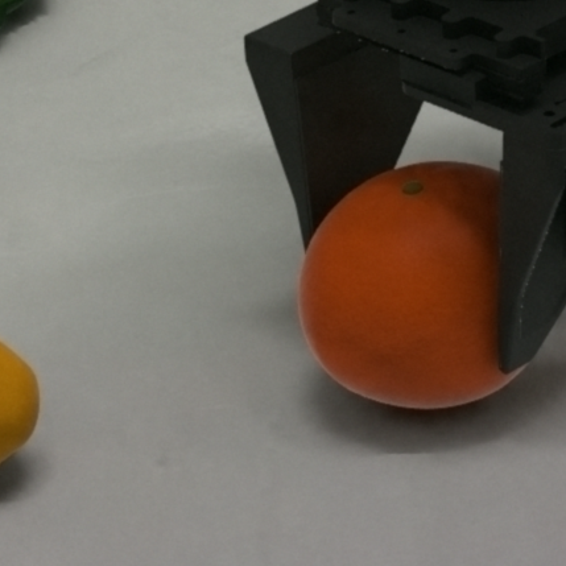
Q: How far would I have to move to get from the orange fruit at pixel column 437, row 308 to pixel column 440, row 337 in a straight line?
A: The actual distance between the orange fruit at pixel column 437, row 308 and pixel column 440, row 337 is close to 0.9 cm.
Q: How far would I have to move to get from pixel column 500, row 248 to pixel column 504, row 166 in a straight line?
A: The actual distance between pixel column 500, row 248 and pixel column 504, row 166 is close to 2.7 cm.
Q: How far would I have to move to get from pixel column 24, row 425 to pixel column 533, row 140 in a straight line?
A: The actual distance between pixel column 24, row 425 and pixel column 533, row 140 is close to 16.9 cm.
Q: How far would I have to move to get from pixel column 329, row 247 to pixel column 28, row 400 in a straight line?
A: The actual distance between pixel column 329, row 247 and pixel column 28, row 400 is close to 9.7 cm.
Q: Let me know the depth of the orange fruit at pixel column 437, row 308.
A: The z-distance from the camera to the orange fruit at pixel column 437, row 308 is 102.4 cm.
Q: What's the distance from my viewpoint to pixel column 329, row 247?
A: The distance between the camera and pixel column 329, row 247 comes out to 104.2 cm.
